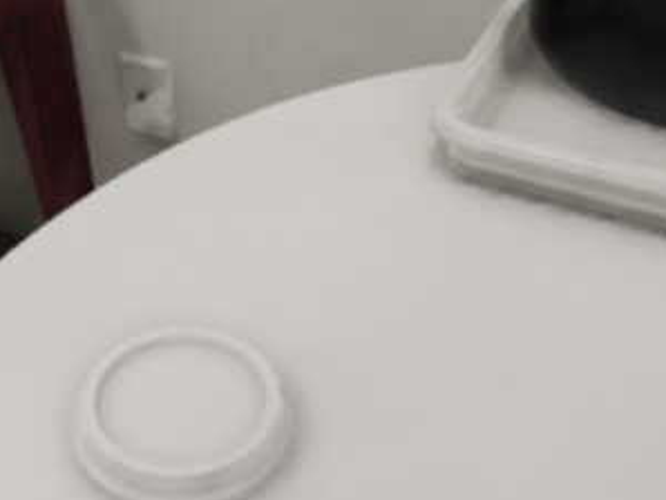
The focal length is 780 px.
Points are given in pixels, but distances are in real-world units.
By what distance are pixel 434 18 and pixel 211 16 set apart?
28.1cm

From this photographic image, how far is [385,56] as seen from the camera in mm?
937

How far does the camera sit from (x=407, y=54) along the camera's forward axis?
926mm

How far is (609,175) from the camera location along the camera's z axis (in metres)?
0.411

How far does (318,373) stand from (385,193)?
14.5 centimetres

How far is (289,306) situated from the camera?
14.35 inches

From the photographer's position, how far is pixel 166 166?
452 millimetres

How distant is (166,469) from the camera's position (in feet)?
0.867

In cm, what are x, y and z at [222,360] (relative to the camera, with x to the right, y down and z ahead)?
(-4.6, 4.6, 31.5)

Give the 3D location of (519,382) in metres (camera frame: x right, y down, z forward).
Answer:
(0.078, 0.057, 0.339)

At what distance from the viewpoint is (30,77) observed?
40.91 inches

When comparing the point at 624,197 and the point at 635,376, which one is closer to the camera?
the point at 635,376

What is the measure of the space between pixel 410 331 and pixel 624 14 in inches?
9.46

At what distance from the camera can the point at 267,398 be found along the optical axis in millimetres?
295

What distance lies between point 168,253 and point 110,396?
0.360 ft

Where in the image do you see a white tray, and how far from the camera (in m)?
[497, 117], 0.513 m
